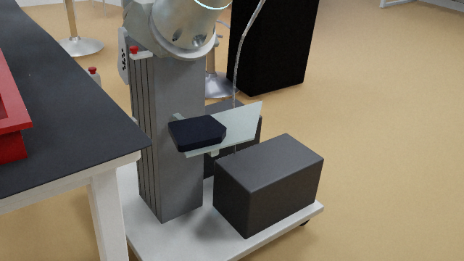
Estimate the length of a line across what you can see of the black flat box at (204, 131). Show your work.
Physical size ≈ 14.1 cm
Opposite edges: (171, 138), (226, 127)
Size in the image = √((226 - 171)² + (138 - 127)²) = 56 px
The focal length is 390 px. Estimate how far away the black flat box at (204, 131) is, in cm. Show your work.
Distance from the camera = focal length × physical size / size in the image = 390 × 14.1 / 56 = 98.2 cm
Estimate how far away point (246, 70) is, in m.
2.205
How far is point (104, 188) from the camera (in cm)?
57.4
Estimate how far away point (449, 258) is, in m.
1.346
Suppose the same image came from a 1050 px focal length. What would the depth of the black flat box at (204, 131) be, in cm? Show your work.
Distance from the camera = focal length × physical size / size in the image = 1050 × 14.1 / 56 = 264.4 cm
